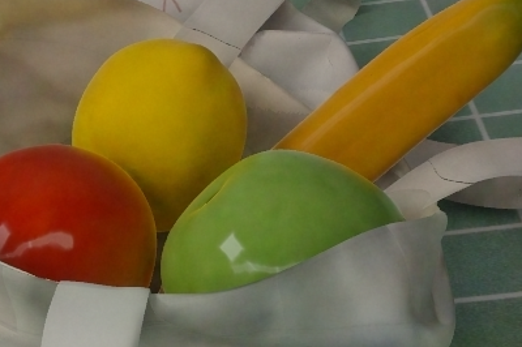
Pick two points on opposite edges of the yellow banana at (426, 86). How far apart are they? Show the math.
Physical size: about 3.3 cm
Endpoints: (391, 44), (451, 116)
Size in pixels = sqrt((451 - 391)^2 + (116 - 44)^2) = 94 px
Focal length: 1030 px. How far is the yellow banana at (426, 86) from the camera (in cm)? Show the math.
Distance from the camera = focal length * physical size / size in pixels = 1030 * 3.3 / 94 = 36.2 cm
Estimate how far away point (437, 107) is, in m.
0.362
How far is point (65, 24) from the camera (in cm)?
41.3
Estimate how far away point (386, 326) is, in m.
0.282
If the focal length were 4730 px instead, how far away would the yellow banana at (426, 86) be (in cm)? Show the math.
Distance from the camera = focal length * physical size / size in pixels = 4730 * 3.3 / 94 = 166.1 cm
